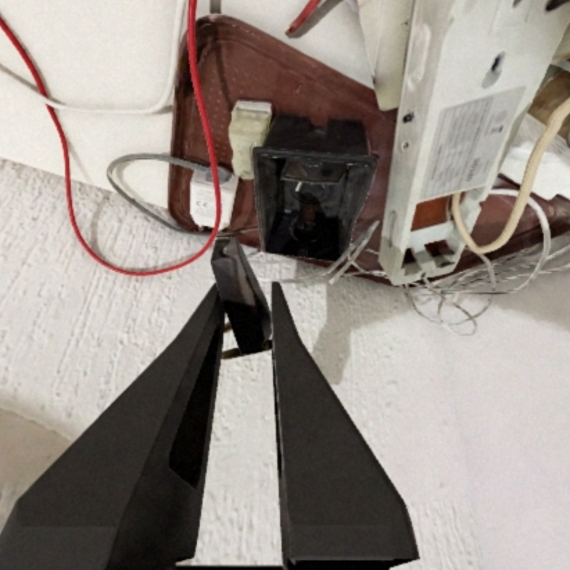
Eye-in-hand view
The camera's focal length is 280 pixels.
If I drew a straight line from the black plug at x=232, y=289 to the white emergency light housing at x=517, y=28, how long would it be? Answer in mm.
It comes to 132 mm.

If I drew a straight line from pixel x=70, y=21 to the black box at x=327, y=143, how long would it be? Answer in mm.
It comes to 149 mm.

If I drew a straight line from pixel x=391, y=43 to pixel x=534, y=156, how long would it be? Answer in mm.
It comes to 73 mm.

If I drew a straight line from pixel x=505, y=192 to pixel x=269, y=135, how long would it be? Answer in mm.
It comes to 147 mm.

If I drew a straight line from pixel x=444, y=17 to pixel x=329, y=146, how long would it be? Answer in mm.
It comes to 70 mm.

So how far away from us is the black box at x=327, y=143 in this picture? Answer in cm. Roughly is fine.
14 cm from the camera.

